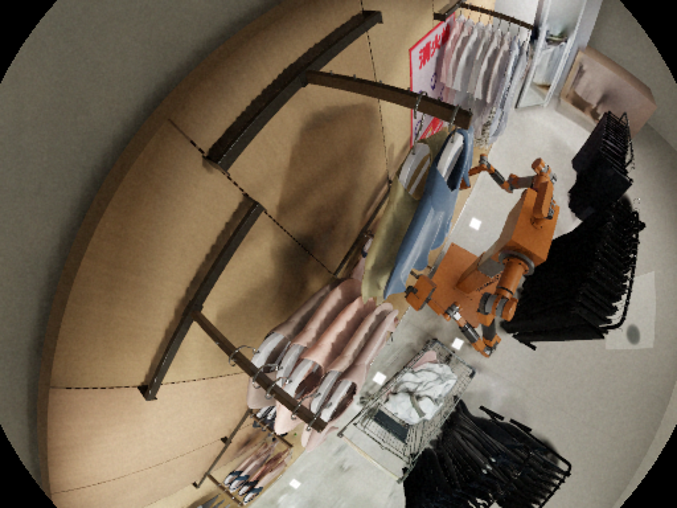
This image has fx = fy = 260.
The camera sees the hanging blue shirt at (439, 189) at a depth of 44.2 centimeters.
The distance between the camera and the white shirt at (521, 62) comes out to 81.4 centimeters.
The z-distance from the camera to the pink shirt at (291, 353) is 53.8 centimeters.
